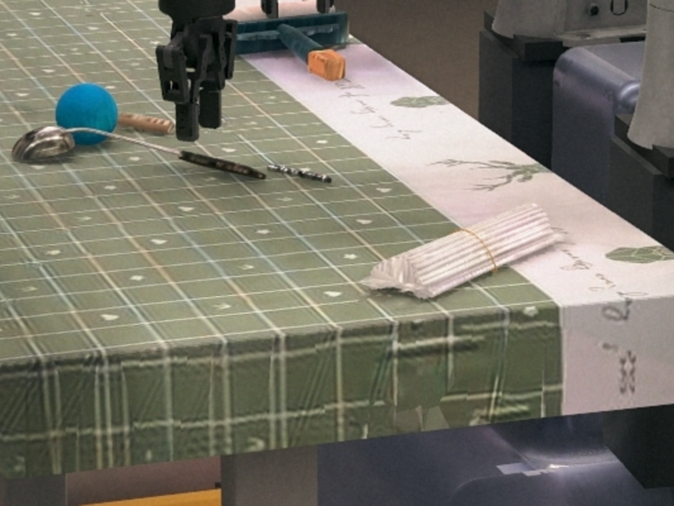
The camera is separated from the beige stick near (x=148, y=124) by 322 cm.
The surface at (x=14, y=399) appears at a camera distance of 254 cm.
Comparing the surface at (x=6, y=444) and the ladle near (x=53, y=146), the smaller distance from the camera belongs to the surface at (x=6, y=444).
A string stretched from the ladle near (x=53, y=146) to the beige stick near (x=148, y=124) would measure 14 cm.
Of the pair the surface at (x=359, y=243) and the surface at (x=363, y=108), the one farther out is the surface at (x=363, y=108).
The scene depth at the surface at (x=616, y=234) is 287 cm.
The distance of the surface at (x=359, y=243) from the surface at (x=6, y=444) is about 45 cm.
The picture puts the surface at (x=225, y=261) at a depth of 280 cm.
